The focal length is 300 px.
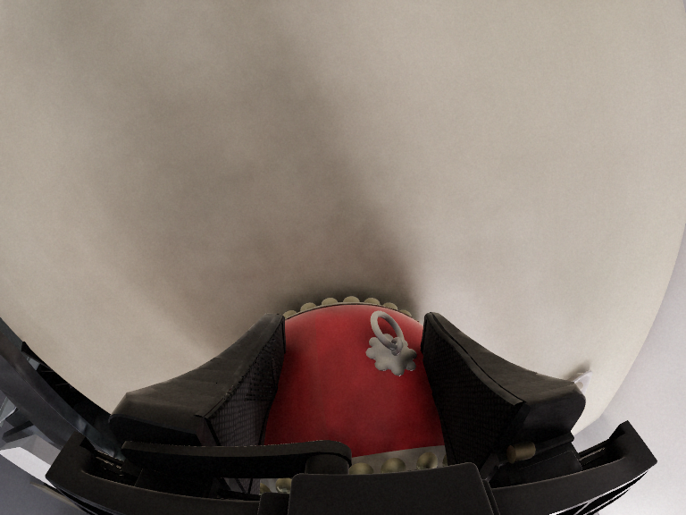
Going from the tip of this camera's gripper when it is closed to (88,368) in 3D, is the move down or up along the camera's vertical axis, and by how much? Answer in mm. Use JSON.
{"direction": "down", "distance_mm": 64}

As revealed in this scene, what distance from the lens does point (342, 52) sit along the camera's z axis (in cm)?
10.3

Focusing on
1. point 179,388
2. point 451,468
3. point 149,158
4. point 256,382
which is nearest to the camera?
point 451,468

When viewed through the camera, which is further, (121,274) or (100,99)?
(121,274)

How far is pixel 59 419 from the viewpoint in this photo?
18.3cm

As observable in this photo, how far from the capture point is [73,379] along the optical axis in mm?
188

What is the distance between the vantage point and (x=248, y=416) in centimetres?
7.7

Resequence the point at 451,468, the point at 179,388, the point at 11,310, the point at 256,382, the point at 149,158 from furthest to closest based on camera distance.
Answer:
1. the point at 11,310
2. the point at 149,158
3. the point at 256,382
4. the point at 179,388
5. the point at 451,468

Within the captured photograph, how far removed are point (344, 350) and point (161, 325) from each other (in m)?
0.127

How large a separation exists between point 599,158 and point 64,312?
39.3cm

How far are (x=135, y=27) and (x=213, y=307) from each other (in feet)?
0.505

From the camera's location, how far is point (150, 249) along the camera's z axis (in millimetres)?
137

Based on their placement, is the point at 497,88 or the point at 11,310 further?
the point at 11,310

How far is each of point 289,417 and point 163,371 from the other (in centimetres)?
15.2

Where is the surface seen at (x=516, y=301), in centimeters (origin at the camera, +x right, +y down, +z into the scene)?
(12.9, 3.3, 19.5)

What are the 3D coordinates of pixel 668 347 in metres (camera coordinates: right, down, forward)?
(0.551, 0.152, 0.268)

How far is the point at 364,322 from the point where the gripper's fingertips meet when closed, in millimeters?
14

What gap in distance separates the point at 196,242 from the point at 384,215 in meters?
0.096

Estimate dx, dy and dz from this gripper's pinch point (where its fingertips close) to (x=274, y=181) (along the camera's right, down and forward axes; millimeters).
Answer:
(-35, -68, 9)

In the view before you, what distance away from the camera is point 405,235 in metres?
0.153

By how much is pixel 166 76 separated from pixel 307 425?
0.151 m

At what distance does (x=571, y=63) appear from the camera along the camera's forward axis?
108 millimetres

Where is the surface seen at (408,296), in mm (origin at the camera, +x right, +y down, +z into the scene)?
(39, 23, 175)

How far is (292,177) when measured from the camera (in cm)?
13.0

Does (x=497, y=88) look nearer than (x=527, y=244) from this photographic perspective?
Yes

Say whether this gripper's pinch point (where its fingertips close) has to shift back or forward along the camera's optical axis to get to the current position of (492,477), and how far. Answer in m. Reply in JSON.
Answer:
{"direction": "back", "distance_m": 0.064}

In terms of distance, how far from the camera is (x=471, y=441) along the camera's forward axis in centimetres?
6.8
